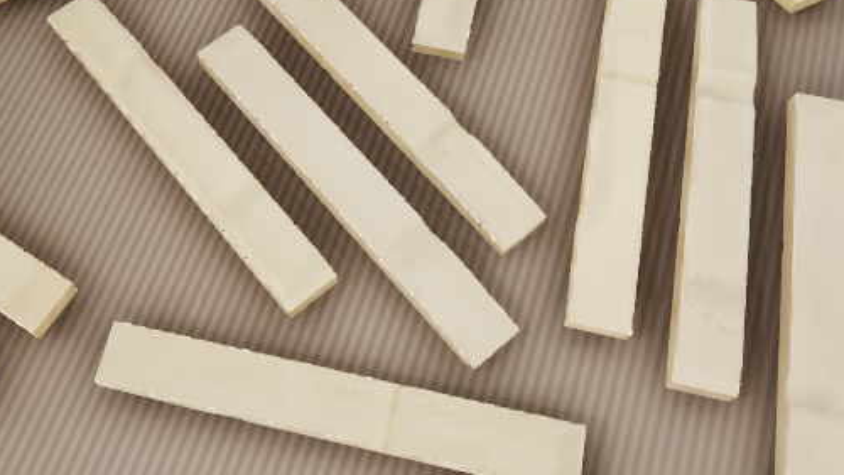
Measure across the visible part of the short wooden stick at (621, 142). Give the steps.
Physical size ≈ 1.1 cm
Endpoints: (587, 139), (651, 146)
Apparent size = sqrt((651 - 587)^2 + (146 - 139)^2) = 64 px
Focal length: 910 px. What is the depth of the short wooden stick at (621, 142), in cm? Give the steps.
Depth = focal length * physical size / apparent size = 910 * 1.1 / 64 = 15.6 cm
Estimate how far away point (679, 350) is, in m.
0.14
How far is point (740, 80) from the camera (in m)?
0.16
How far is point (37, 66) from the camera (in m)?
0.17
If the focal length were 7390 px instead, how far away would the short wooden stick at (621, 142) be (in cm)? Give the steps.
Depth = focal length * physical size / apparent size = 7390 * 1.1 / 64 = 127.0 cm
